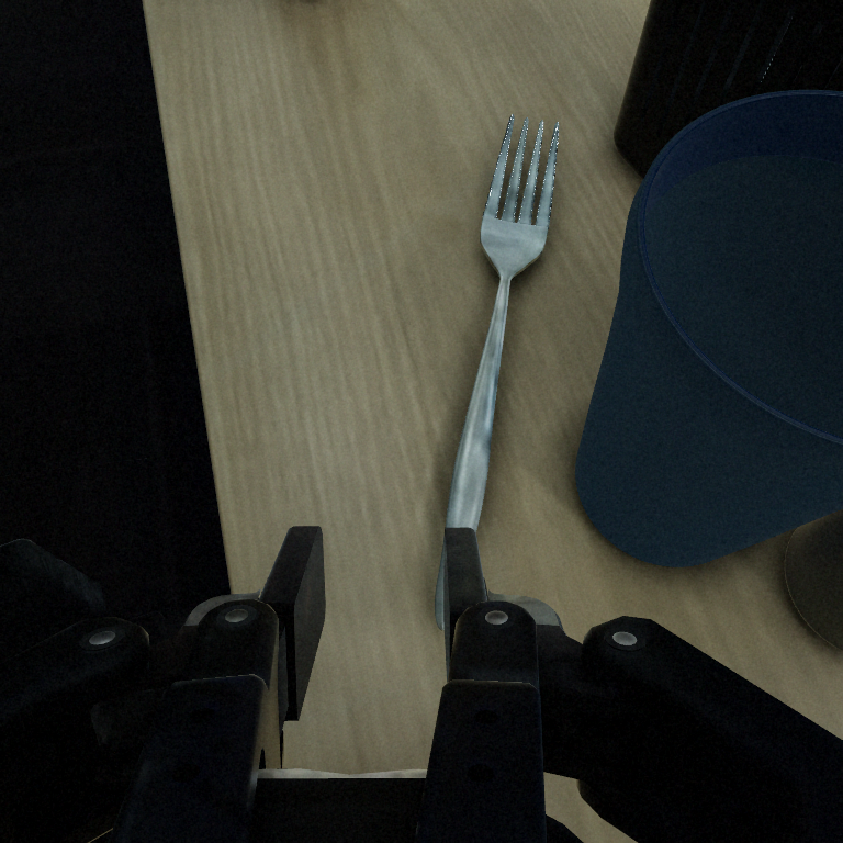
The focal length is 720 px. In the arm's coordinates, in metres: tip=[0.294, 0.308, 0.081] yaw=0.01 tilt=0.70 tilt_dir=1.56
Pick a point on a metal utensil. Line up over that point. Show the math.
Metal utensil: pixel (513, 240)
Going straight down, the gripper lands at: (390, 625)
Offset right in the image ≈ 0.045 m
Offset up in the image ≈ 0.147 m
Image right, in the arm's axes = (cos(yaw), sin(yaw)) = (cos(0.01), sin(0.01)) = (1.000, 0.010)
Image up, in the arm's axes = (-sin(yaw), cos(yaw)) = (-0.010, 1.000)
Move = offset right * image right + offset up * image up = 0.045 * (1.000, 0.010) + 0.147 * (-0.010, 1.000) = (0.044, 0.147) m
Target = tip + move = (0.294, 0.308) + (0.044, 0.147) = (0.338, 0.455) m
Length of the move = sqrt(0.044^2 + 0.147^2) = 0.153 m
Lined up before moving (within 0.02 m)? 0.153 >= 0.02, so no
